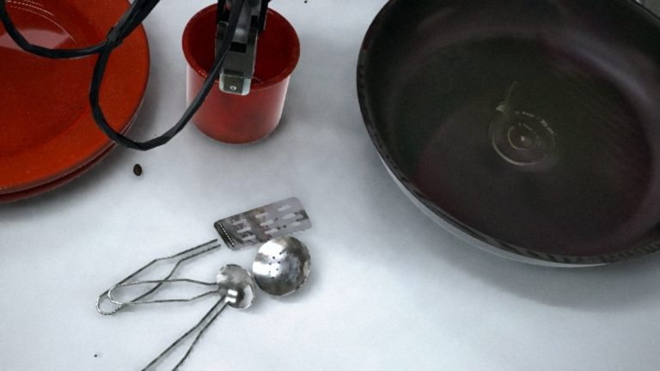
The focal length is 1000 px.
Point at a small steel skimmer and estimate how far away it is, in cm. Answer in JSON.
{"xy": [264, 268], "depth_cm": 75.6}
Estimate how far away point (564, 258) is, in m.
0.736
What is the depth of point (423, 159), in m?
0.839
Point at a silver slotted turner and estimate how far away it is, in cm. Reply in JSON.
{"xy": [224, 229], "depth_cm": 76.9}
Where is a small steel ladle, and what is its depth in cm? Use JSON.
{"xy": [231, 288], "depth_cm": 74.1}
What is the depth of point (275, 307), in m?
0.743
